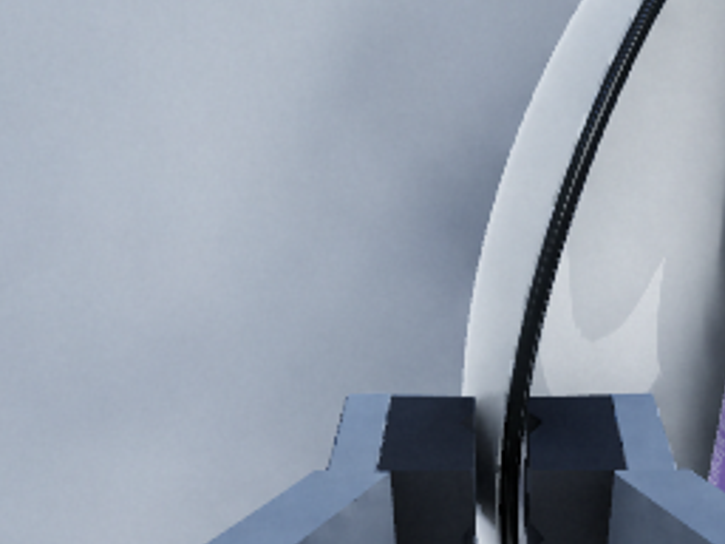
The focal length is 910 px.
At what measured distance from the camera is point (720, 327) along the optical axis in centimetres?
15.0

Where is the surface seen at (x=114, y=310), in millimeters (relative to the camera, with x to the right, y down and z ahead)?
(-43, 7, 152)

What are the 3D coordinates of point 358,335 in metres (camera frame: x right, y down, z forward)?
(-0.001, 0.013, 0.178)

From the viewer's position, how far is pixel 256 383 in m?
0.170

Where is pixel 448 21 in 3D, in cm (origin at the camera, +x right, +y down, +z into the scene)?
(1.6, -4.7, 16.5)

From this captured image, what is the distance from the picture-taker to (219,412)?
0.552 ft

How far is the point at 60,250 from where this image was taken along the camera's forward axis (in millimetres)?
144

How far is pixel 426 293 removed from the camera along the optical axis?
183 millimetres

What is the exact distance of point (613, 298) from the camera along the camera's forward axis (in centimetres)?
13.2

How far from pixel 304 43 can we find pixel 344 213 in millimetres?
33

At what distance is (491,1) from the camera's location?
167 millimetres

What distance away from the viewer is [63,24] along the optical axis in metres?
0.132

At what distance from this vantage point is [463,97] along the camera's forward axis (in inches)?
6.76
